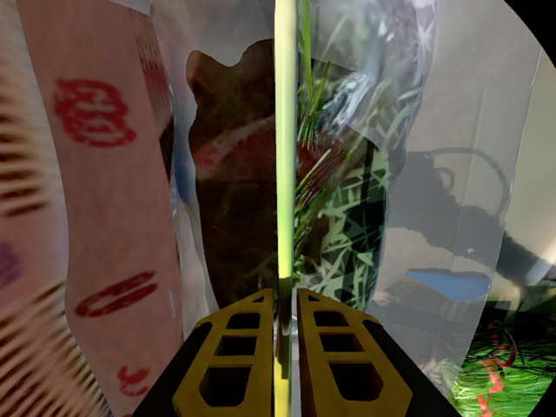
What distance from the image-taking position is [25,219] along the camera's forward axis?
127 millimetres

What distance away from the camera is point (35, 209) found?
0.132 meters

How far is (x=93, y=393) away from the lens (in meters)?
0.174

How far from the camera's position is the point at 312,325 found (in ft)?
0.207

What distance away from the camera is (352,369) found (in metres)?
0.049

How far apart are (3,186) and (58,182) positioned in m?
0.029

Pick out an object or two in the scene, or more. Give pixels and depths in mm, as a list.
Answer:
- green onion stalk [286, 78]: 58 mm

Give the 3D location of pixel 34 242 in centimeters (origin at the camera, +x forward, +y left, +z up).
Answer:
(13.1, 16.3, -2.3)

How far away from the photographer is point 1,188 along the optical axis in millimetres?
116

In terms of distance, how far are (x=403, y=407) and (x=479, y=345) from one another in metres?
0.688

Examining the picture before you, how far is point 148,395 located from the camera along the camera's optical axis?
0.041 meters

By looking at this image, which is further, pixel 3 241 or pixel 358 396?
pixel 3 241

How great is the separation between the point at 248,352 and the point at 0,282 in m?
0.164

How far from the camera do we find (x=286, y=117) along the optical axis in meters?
0.061

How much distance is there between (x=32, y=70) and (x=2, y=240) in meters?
0.112

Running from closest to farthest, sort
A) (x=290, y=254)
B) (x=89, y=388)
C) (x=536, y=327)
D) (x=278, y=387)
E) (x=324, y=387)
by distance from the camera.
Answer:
(x=324, y=387) → (x=290, y=254) → (x=278, y=387) → (x=89, y=388) → (x=536, y=327)

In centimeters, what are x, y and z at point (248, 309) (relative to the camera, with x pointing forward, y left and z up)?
(7.3, 1.1, -3.8)

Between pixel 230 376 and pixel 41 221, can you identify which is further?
pixel 41 221
